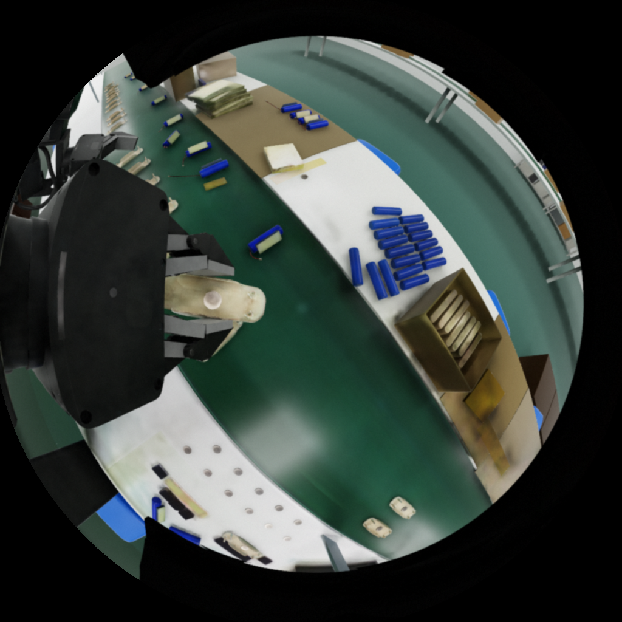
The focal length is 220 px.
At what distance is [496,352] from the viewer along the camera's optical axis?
1.328 feet

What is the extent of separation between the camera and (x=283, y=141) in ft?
1.390

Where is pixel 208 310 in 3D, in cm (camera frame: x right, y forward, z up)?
(-8.2, 16.3, 0.1)

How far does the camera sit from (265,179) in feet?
1.291

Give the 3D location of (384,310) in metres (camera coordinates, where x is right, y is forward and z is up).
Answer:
(0.131, 0.375, 0.001)

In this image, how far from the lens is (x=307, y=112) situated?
0.443 m

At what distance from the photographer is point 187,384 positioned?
0.302 metres

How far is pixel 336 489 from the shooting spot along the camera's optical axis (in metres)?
0.305

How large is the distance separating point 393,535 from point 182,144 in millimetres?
1109

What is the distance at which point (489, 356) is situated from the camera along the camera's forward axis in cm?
31.5

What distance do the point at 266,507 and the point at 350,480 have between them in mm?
160

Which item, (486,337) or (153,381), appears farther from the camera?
(486,337)

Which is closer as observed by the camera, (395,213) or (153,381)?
(153,381)

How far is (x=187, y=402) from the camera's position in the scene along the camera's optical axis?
0.958 ft

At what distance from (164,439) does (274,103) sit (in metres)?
0.894

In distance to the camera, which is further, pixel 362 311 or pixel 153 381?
pixel 362 311

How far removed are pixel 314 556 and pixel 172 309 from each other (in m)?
0.537
